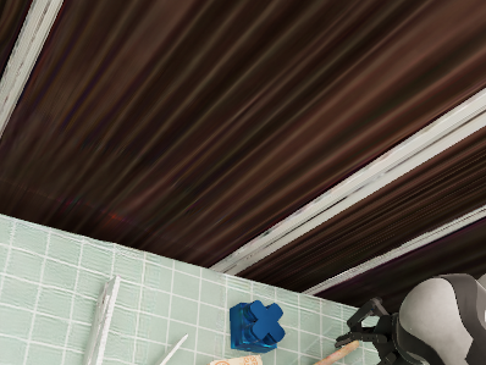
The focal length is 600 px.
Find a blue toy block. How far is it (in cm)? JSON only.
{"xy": [244, 327], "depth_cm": 87.9}
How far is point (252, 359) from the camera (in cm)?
84.4
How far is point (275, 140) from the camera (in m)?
0.839
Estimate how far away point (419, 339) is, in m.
0.579
